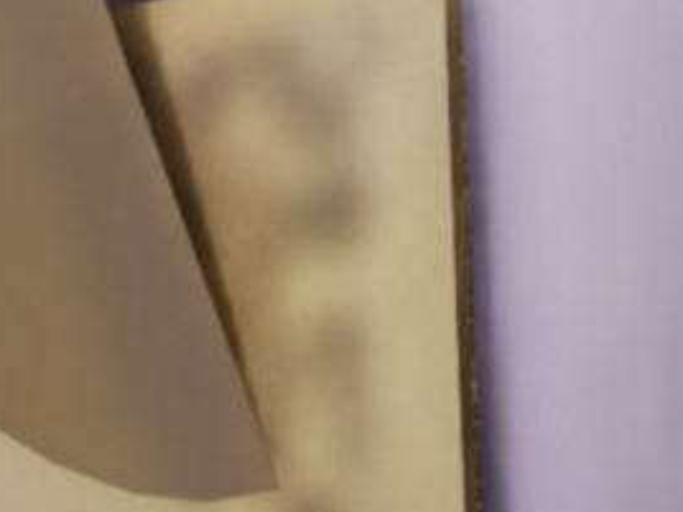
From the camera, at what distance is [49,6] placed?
0.083 m

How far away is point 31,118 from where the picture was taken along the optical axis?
8.4 centimetres

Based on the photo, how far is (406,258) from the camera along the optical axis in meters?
0.081

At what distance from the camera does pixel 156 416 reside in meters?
0.084

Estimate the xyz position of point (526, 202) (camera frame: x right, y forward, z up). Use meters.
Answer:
(0.010, 0.090, 0.003)

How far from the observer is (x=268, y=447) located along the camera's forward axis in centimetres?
8.3

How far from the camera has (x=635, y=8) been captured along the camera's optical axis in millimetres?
88

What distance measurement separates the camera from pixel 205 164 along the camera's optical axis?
0.282 feet

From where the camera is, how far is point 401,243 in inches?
3.18

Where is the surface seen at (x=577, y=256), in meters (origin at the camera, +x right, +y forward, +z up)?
(0.013, 0.089, 0.000)

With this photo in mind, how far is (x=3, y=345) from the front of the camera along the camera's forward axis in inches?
3.44
